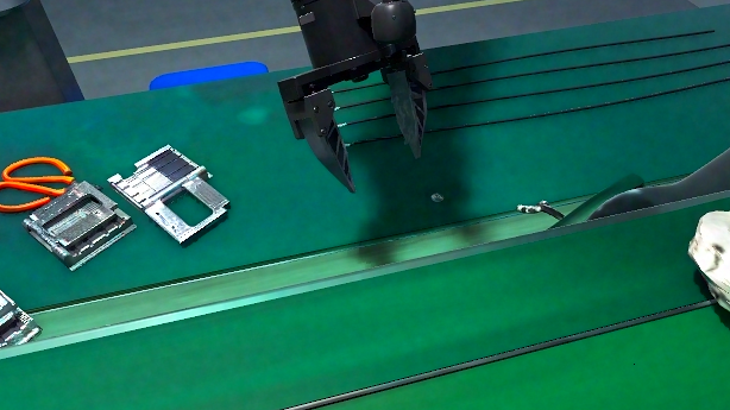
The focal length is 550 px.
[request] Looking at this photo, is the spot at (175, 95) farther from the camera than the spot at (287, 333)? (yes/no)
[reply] Yes.
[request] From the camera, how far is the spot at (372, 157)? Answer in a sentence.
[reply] Seen from the camera, the spot at (372, 157) lies at a depth of 64.6 cm.
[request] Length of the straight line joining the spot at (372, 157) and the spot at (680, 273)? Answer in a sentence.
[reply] The actual distance between the spot at (372, 157) and the spot at (680, 273) is close to 34.5 cm.
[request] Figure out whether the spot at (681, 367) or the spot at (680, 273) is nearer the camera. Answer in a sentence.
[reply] Of the spot at (680, 273) and the spot at (681, 367), the one in front from the camera's view is the spot at (681, 367).
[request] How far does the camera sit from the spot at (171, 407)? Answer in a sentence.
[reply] Seen from the camera, the spot at (171, 407) lies at a depth of 34.5 cm.
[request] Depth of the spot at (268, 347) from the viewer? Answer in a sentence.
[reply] The camera's distance to the spot at (268, 347) comes out to 37.3 cm.
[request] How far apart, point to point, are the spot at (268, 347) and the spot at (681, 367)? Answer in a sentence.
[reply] The vector from the spot at (268, 347) to the spot at (681, 367) has a length of 27.5 cm.
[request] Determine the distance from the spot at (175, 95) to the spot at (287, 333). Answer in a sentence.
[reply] Between the spot at (175, 95) and the spot at (287, 333), the distance is 47.9 cm.
